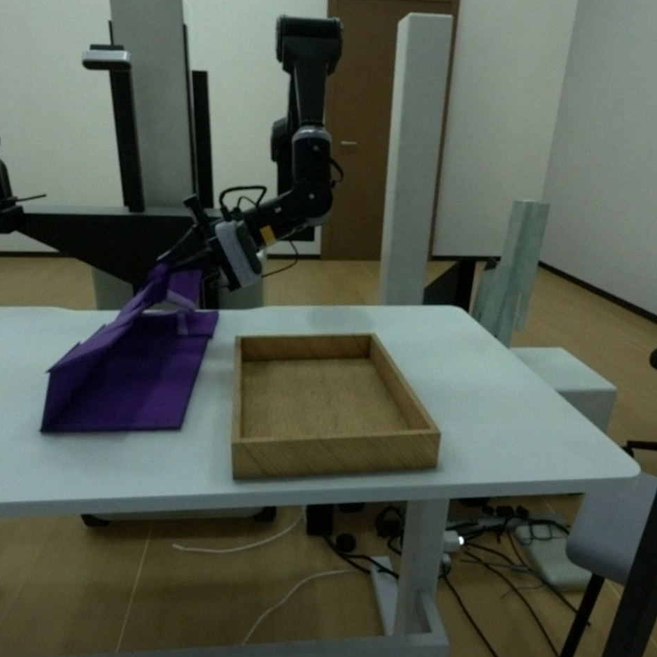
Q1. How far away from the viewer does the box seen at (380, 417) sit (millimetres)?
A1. 633 millimetres or so.

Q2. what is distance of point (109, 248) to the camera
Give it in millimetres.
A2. Looks like 1179 millimetres.

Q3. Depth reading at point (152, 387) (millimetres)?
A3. Depth: 686 millimetres.

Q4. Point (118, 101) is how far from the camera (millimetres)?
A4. Close to 1096 millimetres.

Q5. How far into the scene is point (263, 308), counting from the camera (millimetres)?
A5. Somewhere near 1037 millimetres.

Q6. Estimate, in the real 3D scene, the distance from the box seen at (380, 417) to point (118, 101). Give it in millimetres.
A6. Around 890 millimetres, point to point.

